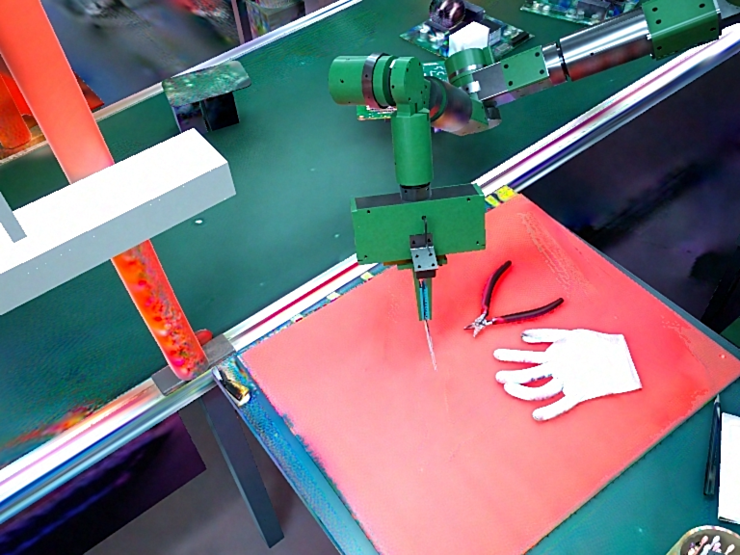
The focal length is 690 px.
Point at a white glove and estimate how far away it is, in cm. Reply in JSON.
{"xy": [574, 362], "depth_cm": 89.8}
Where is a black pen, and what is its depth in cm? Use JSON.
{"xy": [712, 441], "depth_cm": 82.2}
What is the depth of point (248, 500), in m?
1.299
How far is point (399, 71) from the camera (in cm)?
72.7
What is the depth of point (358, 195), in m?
1.153
